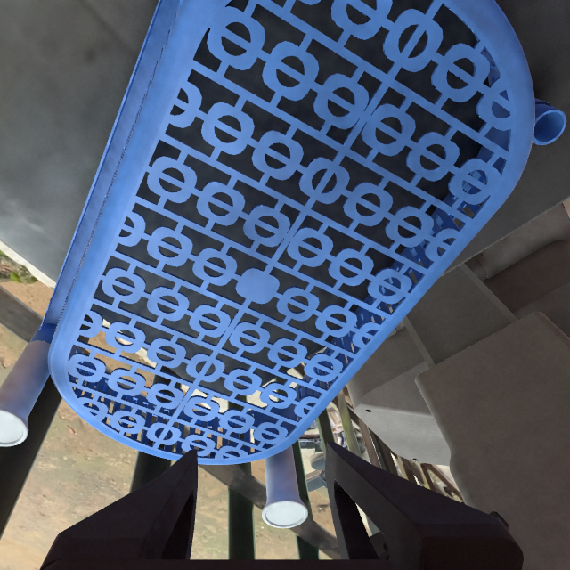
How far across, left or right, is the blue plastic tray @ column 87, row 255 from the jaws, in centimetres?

8.7 centimetres to the left

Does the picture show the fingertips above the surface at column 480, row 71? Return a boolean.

False

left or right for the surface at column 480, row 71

Right

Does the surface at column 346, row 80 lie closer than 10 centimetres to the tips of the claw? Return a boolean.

False

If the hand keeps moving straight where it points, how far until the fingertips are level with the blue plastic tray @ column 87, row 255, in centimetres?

8.2 centimetres

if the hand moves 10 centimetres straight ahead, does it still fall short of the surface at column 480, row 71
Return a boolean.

False

